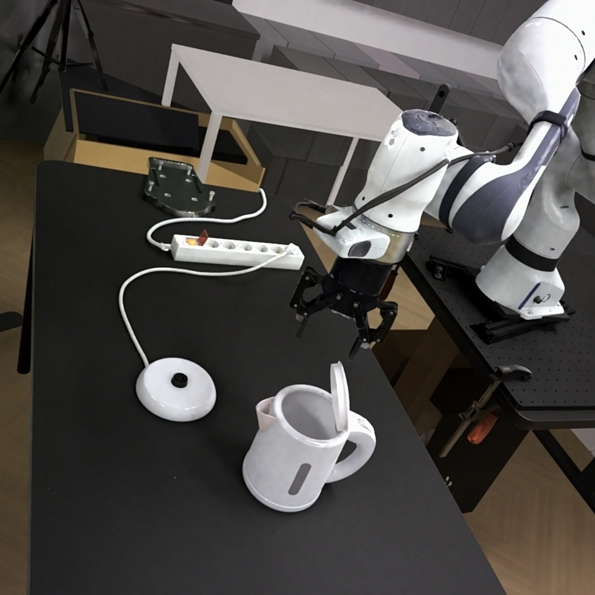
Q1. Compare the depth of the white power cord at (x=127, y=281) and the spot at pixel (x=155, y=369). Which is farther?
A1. the white power cord at (x=127, y=281)

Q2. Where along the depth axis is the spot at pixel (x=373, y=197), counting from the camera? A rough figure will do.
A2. about 76 cm

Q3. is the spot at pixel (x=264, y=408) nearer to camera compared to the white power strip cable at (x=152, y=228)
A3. yep

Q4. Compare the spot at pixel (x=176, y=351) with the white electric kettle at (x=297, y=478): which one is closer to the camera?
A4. the white electric kettle at (x=297, y=478)

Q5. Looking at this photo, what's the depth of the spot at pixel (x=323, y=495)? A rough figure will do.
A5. about 101 cm

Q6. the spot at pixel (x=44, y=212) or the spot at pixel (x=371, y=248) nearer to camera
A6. the spot at pixel (x=371, y=248)

